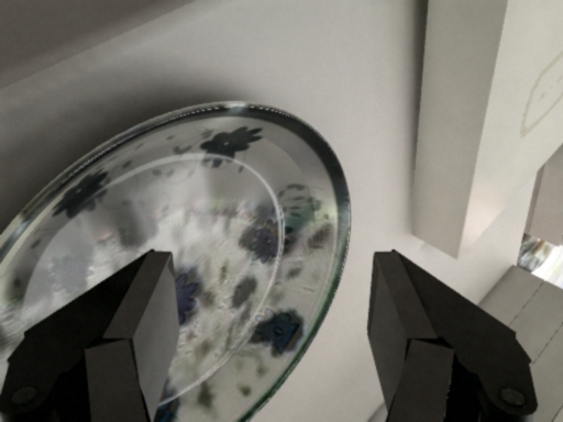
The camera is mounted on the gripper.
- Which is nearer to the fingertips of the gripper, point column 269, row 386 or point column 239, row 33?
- point column 239, row 33
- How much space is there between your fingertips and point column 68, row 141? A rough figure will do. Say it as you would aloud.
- nine centimetres
